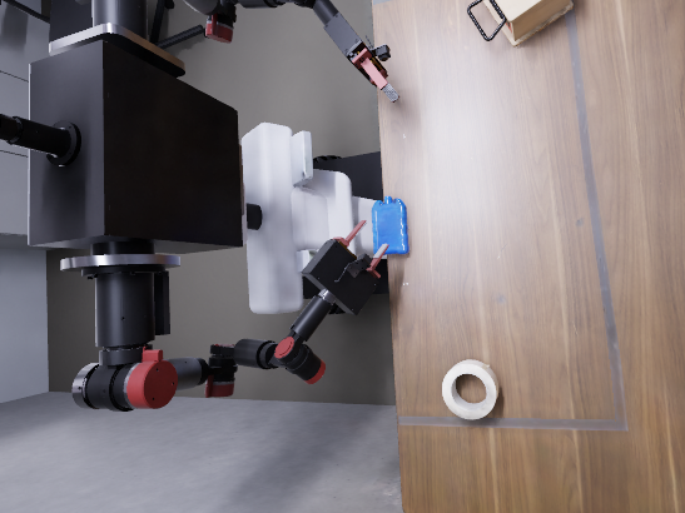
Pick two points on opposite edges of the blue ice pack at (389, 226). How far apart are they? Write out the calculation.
Actual size ≈ 13.8 cm
Endpoints: (388, 196), (391, 253)
Size in pixels = √((391 − 388)² + (253 − 196)²) = 57 px
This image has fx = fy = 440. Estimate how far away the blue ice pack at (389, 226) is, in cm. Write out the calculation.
Distance = focal length × actual size ÷ size in pixels = 440 × 13.8 ÷ 57 = 106.5 cm
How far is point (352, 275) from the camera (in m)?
0.903
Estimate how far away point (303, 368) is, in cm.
83.8
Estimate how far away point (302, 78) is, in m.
2.201
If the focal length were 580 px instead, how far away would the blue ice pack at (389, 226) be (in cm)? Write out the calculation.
Distance = focal length × actual size ÷ size in pixels = 580 × 13.8 ÷ 57 = 140.4 cm
